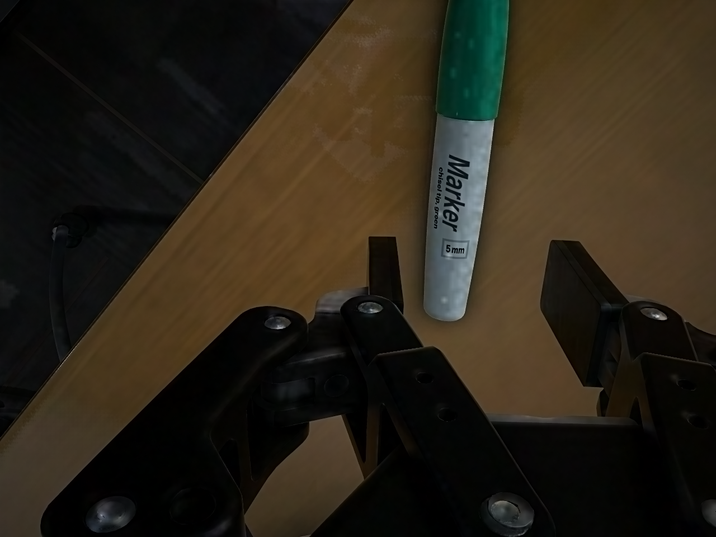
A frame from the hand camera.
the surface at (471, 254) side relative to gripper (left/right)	right
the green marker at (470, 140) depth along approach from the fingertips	0.062 m
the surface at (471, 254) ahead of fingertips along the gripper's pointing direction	0.065 m
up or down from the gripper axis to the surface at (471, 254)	down
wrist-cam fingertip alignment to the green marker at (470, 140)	right: 0.008 m and up: 0.023 m
